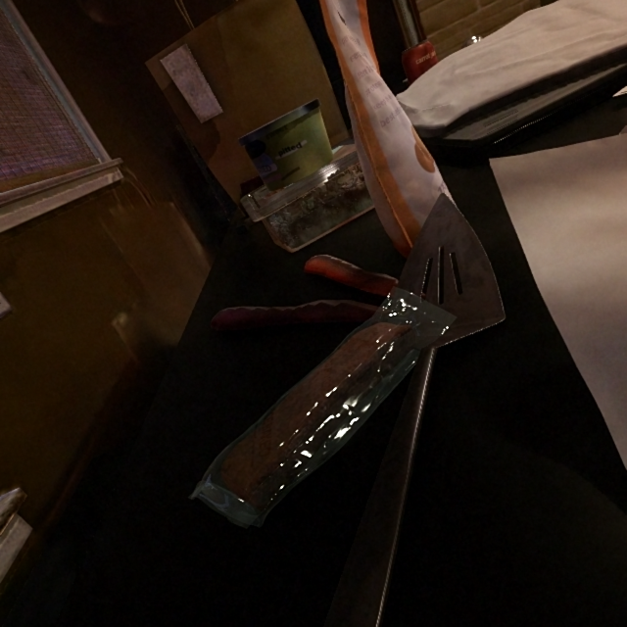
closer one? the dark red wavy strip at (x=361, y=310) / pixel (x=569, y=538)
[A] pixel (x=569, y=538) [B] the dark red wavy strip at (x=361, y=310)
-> [A] pixel (x=569, y=538)
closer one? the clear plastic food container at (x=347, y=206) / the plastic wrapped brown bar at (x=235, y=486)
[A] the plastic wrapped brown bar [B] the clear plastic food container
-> [A] the plastic wrapped brown bar
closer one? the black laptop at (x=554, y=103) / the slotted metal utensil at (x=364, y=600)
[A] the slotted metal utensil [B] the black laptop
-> [A] the slotted metal utensil
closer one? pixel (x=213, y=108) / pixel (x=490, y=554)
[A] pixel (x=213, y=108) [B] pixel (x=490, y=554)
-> [B] pixel (x=490, y=554)
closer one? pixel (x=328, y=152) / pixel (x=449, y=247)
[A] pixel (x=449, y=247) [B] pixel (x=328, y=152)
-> [A] pixel (x=449, y=247)
